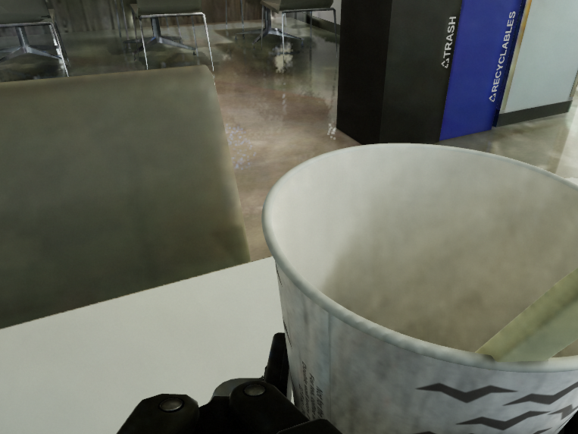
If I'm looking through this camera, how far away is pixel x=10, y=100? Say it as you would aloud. Nineteen inches
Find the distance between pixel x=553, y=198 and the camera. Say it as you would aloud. Five inches
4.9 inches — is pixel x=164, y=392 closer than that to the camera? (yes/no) No
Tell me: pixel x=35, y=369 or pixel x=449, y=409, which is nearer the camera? Pixel x=449, y=409
